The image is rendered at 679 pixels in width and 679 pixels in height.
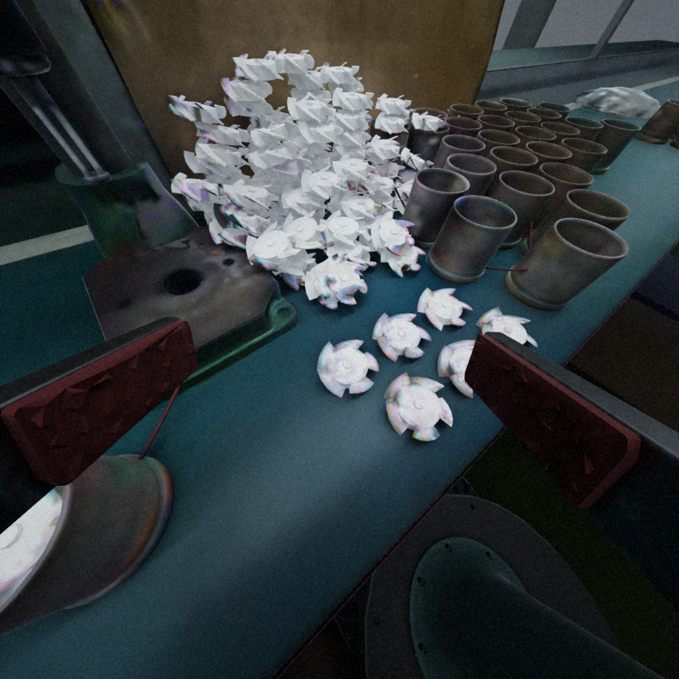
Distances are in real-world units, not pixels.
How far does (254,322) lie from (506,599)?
0.527 meters

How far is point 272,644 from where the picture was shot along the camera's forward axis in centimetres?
10.6

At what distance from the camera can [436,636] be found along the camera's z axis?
0.391m

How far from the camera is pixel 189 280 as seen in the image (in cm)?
20.5

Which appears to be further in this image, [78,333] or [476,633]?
[476,633]

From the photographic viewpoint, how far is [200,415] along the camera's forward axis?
159mm

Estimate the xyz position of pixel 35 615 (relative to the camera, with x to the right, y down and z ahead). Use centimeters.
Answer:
(-10.8, 9.8, 8.0)

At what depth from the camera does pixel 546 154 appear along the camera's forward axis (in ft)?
1.054

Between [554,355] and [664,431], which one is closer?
[664,431]

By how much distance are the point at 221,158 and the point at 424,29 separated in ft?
1.292

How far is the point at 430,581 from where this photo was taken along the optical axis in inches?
17.48

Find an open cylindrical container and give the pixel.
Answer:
(477, 243)

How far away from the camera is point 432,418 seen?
0.156m

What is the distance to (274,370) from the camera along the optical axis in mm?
180

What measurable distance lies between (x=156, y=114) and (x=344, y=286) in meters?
0.246

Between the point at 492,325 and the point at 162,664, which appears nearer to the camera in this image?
the point at 162,664

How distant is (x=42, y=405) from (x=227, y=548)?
0.450 ft

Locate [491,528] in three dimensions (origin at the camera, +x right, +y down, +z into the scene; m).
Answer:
(0.347, 0.430, 0.514)
